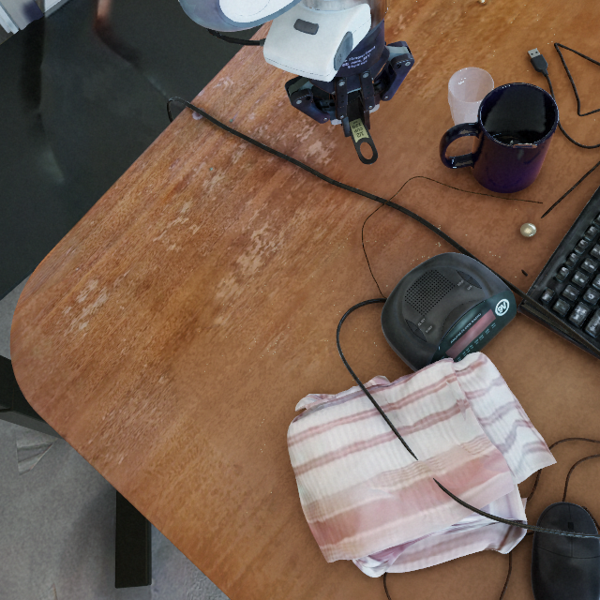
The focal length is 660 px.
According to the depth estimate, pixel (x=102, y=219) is 84.4 cm from the camera.
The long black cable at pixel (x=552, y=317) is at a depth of 68.3 cm.
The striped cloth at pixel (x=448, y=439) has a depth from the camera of 61.7 cm.
